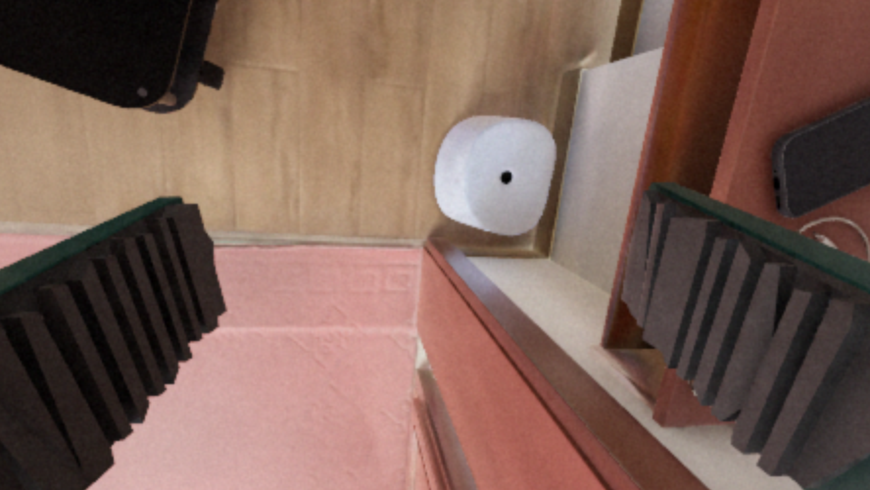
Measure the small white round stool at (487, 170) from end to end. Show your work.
Physical span: about 29.0 cm
Edges: (437, 159), (550, 185)
Span in pixels = sqrt((550 - 437)^2 + (185 - 159)^2) = 116 px
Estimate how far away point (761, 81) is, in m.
0.353
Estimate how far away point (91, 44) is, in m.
0.577
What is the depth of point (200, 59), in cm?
69.7
